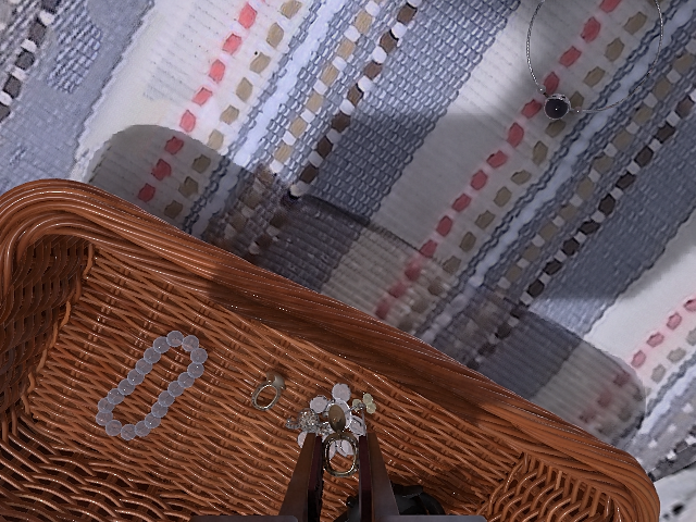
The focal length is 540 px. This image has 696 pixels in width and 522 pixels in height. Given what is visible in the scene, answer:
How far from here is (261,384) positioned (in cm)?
26.7

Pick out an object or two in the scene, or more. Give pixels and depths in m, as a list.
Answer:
- small earring [271, 381]: 0.260 m
- translucent bead bracelet [112, 430]: 0.270 m
- silver chain [552, 103]: 0.231 m

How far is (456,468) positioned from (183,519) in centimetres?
15.0

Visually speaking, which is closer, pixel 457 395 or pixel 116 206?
pixel 116 206

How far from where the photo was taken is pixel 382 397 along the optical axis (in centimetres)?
27.8

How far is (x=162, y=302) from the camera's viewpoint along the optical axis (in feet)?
0.843

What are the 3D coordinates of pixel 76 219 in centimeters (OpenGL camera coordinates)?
(-9.5, 1.5, -19.0)

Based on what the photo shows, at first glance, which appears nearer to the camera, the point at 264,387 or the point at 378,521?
the point at 378,521

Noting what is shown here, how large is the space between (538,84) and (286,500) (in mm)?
193

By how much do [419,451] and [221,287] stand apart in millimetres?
153

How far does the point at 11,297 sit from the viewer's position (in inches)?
8.35

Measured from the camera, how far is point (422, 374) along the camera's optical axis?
0.690 feet

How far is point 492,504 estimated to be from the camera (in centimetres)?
29.3

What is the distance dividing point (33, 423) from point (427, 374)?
21.0cm

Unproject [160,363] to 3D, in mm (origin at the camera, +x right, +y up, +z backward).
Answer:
(-94, -51, -269)

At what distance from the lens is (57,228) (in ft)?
0.623

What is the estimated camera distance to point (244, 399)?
0.282 meters

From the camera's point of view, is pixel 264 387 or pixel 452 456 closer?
pixel 264 387
